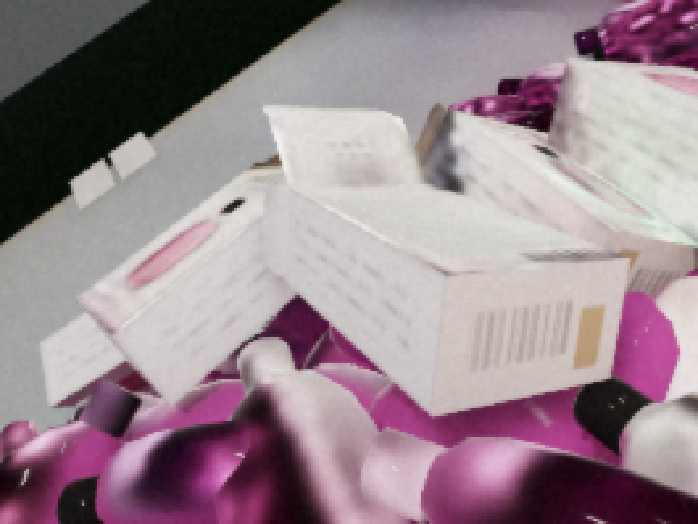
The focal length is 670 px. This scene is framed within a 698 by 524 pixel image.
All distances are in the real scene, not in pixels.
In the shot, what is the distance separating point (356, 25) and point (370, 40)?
1.44 inches

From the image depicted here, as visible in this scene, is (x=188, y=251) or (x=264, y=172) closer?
(x=188, y=251)

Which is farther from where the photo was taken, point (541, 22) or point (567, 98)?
point (541, 22)

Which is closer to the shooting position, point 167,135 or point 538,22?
point 538,22

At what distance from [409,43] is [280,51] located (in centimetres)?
13.6

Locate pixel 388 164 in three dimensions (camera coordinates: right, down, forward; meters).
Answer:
(0.012, -0.031, 0.206)

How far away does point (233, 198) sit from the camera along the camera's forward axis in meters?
0.227

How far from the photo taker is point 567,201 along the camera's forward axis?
0.536 ft

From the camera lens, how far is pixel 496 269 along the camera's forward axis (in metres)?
0.127

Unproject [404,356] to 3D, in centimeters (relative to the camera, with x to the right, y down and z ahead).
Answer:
(1.1, 1.9, 13.7)

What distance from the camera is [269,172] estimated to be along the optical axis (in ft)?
0.756

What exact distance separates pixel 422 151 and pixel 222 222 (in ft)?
0.231

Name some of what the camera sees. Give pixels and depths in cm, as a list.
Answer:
- white box (628,122): 18.0 cm

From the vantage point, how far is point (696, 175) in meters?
0.158

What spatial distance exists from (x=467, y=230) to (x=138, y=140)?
18.67 inches

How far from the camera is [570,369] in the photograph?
143 millimetres

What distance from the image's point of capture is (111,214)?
51.0cm

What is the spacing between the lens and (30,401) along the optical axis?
1.338 feet
